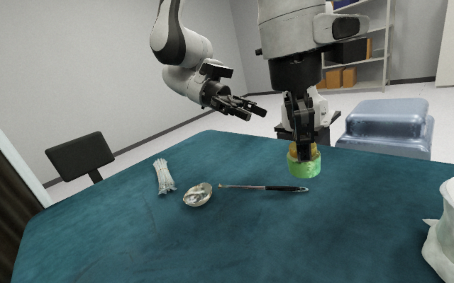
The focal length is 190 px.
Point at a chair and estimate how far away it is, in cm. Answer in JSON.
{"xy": [91, 153], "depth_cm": 106.2}
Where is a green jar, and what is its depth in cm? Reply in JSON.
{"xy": [303, 171], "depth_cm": 33.5}
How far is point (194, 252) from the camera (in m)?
0.336
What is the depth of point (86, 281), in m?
0.336
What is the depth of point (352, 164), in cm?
45.0
